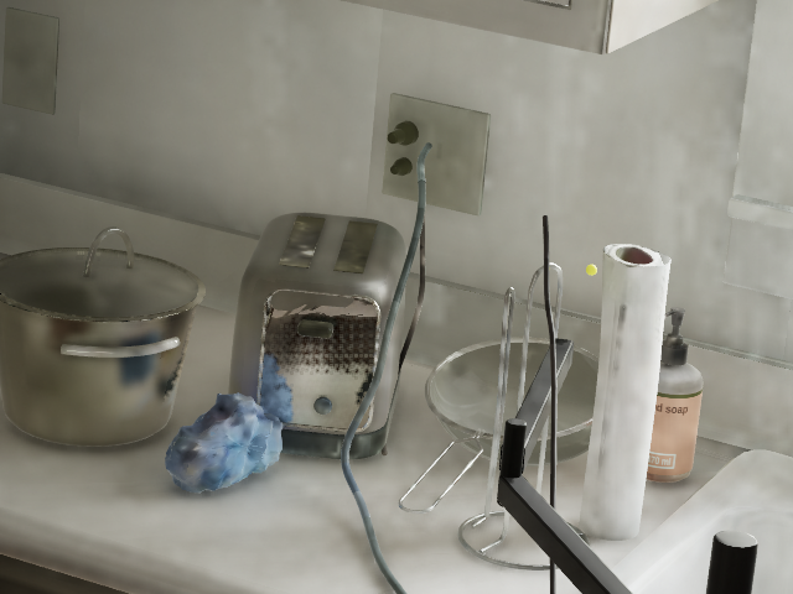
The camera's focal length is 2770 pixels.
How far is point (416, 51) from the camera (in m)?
2.966
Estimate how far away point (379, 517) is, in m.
2.627
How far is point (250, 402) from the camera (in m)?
2.653
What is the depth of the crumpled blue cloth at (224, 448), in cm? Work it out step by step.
Physical size ≈ 11.0 cm
Opposite edges: (181, 488), (263, 412)
Apparent size = √((263 − 181)² + (488 − 412)²) = 112 px
Depth = focal length × physical size ÷ apparent size = 2770 × 11.0 ÷ 112 = 272.1 cm
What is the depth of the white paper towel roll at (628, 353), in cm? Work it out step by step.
Physical size ≈ 28.3 cm
Opposite edges: (611, 540), (638, 245)
Apparent size = √((638 − 611)² + (540 − 245)²) = 296 px
Depth = focal length × physical size ÷ apparent size = 2770 × 28.3 ÷ 296 = 264.8 cm
